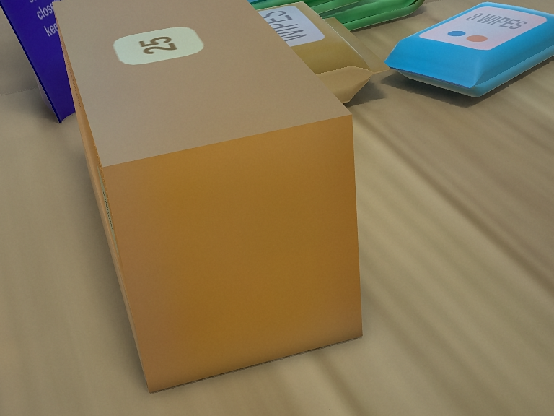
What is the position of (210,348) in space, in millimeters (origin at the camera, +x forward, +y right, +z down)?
(279, -20, 42)

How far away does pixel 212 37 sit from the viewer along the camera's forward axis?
31.5cm

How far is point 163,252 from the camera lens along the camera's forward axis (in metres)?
0.258

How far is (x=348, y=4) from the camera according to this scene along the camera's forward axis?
20.48 inches

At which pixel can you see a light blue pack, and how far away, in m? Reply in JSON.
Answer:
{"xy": [477, 44], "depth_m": 0.437}

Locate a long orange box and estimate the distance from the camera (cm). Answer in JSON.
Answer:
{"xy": [243, 235], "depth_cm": 26.3}

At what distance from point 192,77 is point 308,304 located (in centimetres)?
7.9

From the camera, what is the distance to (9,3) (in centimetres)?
42.8

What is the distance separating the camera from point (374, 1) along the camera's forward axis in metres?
0.527

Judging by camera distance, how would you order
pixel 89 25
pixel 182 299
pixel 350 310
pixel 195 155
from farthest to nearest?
pixel 89 25, pixel 350 310, pixel 182 299, pixel 195 155

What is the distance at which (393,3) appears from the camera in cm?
53.0

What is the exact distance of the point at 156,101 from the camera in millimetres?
274

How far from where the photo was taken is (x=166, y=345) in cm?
27.4

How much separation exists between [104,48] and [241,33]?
4.7 cm

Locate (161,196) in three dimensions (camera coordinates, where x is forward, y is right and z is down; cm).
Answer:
(25.0, -3.1, -0.3)

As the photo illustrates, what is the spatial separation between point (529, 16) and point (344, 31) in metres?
0.093

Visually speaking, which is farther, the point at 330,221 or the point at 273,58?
the point at 273,58

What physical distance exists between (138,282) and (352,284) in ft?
0.217
